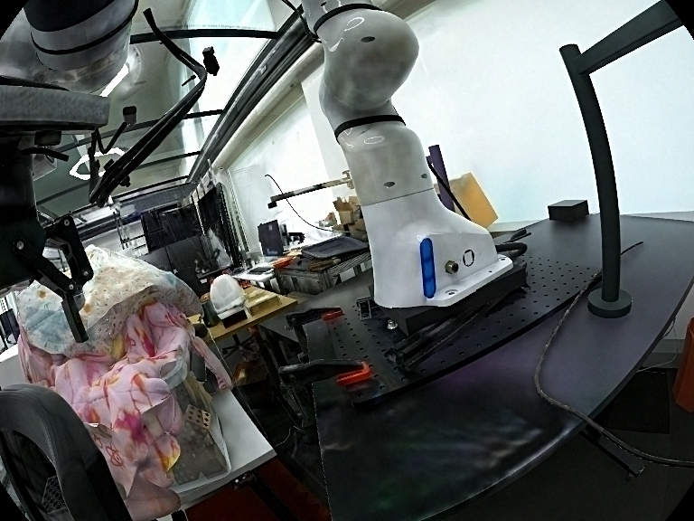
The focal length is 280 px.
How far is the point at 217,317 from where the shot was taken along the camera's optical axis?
1254 mm

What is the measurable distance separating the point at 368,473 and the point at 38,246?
32.2cm

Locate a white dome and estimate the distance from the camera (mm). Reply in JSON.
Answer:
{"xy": [226, 295], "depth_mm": 1294}

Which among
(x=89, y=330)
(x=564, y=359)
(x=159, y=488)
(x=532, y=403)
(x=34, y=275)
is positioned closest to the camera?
(x=34, y=275)

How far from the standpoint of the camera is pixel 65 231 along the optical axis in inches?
5.85

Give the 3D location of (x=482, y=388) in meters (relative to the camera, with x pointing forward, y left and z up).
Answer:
(0.246, -0.137, -0.130)

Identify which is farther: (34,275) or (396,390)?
(396,390)

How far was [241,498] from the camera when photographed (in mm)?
968

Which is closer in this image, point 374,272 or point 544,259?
point 374,272

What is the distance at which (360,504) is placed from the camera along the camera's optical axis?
15.9 centimetres

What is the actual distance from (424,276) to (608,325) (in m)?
0.256

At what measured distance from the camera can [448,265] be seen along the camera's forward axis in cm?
34.9

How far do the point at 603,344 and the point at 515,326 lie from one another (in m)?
0.120

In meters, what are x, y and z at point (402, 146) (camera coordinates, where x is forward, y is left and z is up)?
(0.332, -0.070, 0.144)

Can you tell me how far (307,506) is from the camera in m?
0.901

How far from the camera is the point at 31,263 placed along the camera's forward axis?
0.113m

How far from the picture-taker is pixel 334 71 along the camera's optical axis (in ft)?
0.979

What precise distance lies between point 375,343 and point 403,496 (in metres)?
0.243
